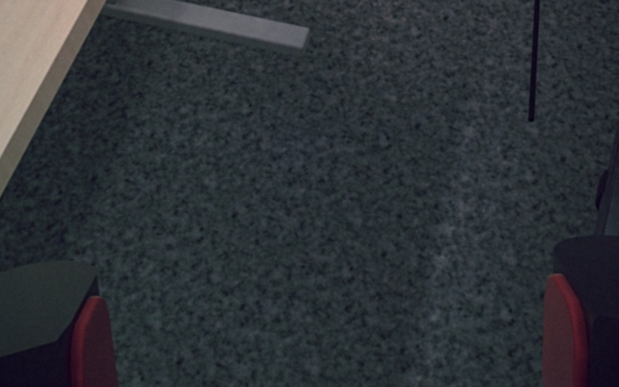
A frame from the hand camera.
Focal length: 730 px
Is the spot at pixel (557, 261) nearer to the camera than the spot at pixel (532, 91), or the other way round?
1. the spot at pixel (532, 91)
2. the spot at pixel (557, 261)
2
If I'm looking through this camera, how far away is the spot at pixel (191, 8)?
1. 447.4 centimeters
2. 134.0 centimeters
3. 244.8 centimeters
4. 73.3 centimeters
2
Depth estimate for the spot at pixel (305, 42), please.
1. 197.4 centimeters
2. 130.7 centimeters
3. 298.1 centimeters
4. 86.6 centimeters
2
